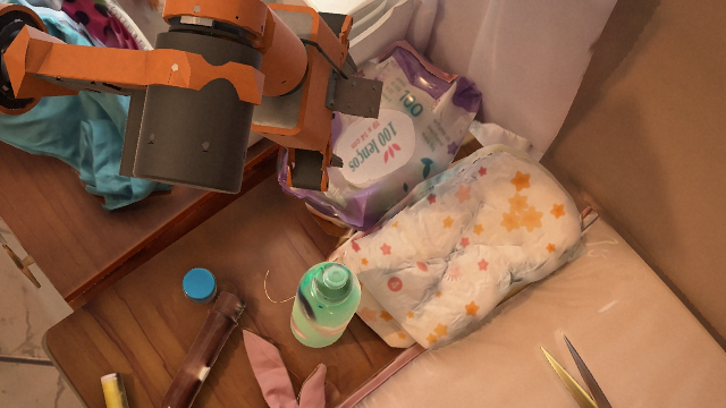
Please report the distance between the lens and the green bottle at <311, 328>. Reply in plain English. Looks like 84.0 cm.
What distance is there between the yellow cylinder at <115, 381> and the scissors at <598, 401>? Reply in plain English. Looks like 44.6 cm.
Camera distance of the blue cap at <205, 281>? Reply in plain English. It's about 91.3 cm away.
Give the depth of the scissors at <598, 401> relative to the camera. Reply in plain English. 86.9 cm.
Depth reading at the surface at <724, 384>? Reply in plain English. It's roughly 85.6 cm from the lens.
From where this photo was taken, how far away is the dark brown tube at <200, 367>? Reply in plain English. It's about 88.2 cm away.
